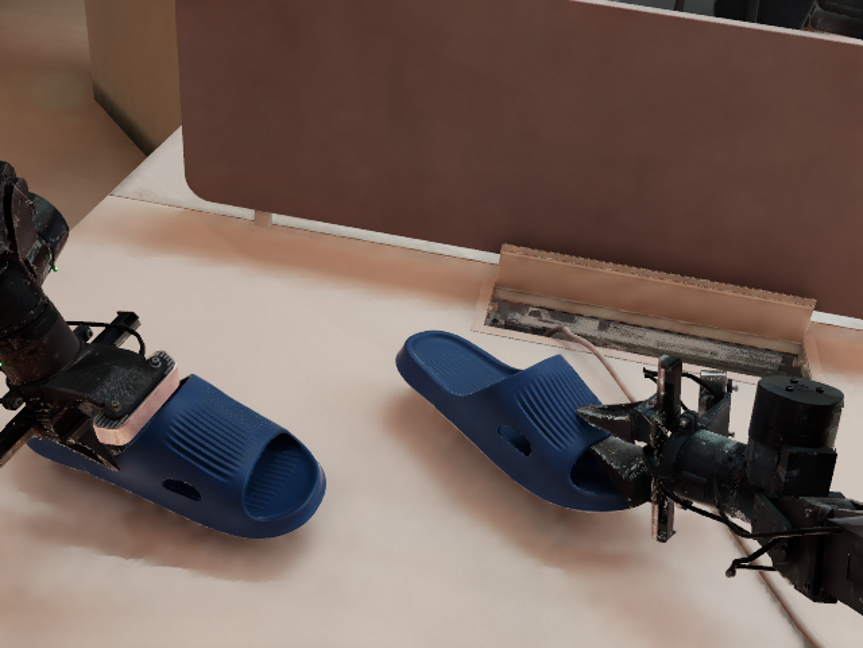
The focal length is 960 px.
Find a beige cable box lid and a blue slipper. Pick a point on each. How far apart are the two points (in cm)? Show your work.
Beige cable box lid: pixel (596, 281), depth ≈ 115.2 cm
Blue slipper: pixel (502, 421), depth ≈ 83.4 cm
Gap across the image ≈ 19.3 cm
Depth gap = 115.2 - 83.4 = 31.8 cm
Distance = √(gap across the image² + depth gap²) = √(19.3² + 31.8²) = 37.2 cm
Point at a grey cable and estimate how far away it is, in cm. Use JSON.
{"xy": [778, 590], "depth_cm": 80.8}
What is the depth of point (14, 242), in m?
0.65
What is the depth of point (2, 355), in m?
0.69
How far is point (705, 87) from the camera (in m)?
1.03
